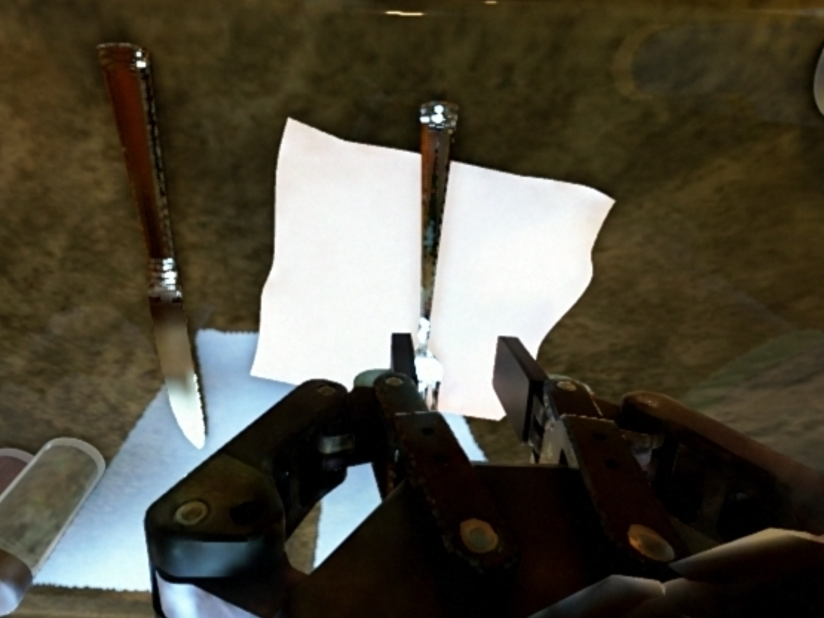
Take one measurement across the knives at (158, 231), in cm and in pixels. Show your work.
Real size ≈ 22.5 cm
Edge pixels: (120, 43), (202, 445)
Apparent size = √((202 - 120)² + (445 - 43)²) = 410 px
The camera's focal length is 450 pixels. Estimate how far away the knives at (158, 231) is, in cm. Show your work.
Depth = focal length · real size / apparent size = 450 · 22.5 / 410 = 24.7 cm
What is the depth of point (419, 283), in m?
0.239
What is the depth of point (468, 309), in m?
0.245
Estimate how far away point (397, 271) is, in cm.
23.6
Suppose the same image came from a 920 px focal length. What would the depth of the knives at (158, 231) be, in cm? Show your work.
Depth = focal length · real size / apparent size = 920 · 22.5 / 410 = 50.5 cm
